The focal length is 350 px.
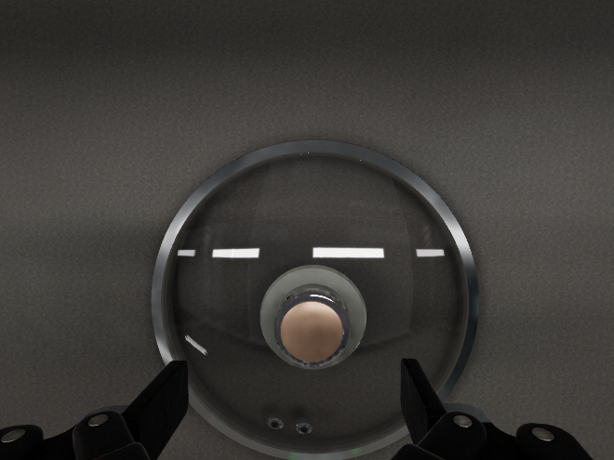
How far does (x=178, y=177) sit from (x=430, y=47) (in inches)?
8.33

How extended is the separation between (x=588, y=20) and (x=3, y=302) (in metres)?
0.492

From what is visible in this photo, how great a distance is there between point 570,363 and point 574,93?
8.13 inches

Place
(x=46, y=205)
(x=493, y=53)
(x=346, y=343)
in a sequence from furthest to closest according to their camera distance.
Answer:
(x=46, y=205), (x=493, y=53), (x=346, y=343)

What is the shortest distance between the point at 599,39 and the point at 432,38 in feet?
0.401

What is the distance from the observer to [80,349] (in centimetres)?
28.9

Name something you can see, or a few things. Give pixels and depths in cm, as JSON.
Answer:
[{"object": "clear glass pot lid", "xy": [376, 253], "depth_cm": 24.0}]

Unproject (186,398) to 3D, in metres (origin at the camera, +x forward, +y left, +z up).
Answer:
(0.146, 0.048, -0.067)

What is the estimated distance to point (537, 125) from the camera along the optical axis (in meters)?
0.252

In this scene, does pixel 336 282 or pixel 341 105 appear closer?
pixel 336 282

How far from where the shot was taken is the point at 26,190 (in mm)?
278

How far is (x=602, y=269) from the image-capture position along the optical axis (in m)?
0.260

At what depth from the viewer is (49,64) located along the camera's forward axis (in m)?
0.268

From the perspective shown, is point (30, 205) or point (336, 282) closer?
point (336, 282)

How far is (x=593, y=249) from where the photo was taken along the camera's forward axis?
0.259 metres

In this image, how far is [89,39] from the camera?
264mm

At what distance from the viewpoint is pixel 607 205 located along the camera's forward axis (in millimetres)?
255

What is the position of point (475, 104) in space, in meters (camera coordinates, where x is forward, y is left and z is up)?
(0.253, -0.126, 0.094)
